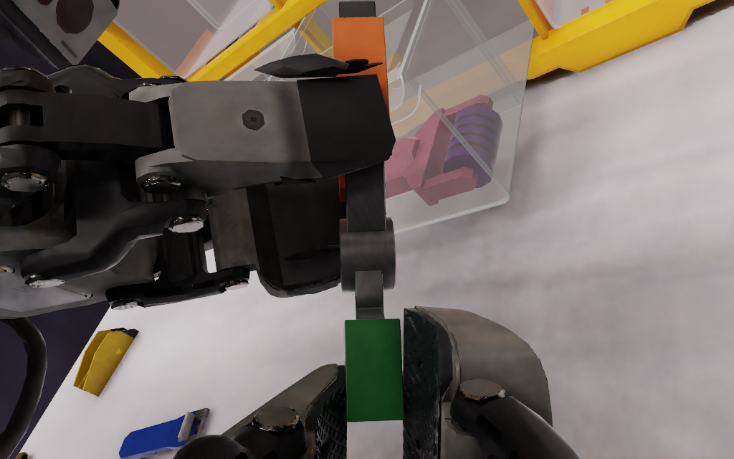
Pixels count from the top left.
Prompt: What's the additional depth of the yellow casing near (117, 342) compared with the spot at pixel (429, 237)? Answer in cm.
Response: Around 18.8 centimeters

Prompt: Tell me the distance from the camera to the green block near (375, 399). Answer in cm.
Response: Around 12.0 centimeters

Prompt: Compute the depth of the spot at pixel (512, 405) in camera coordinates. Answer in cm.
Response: Around 8.2 centimeters

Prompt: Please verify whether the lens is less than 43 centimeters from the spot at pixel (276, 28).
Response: Yes

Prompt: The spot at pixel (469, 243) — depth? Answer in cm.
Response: Around 27.0 centimeters

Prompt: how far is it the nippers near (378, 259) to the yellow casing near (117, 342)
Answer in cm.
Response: Around 42.6 centimeters

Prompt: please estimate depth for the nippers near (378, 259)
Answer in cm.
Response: Around 13.4 centimeters

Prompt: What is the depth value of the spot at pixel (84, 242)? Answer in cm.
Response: Around 11.3 centimeters

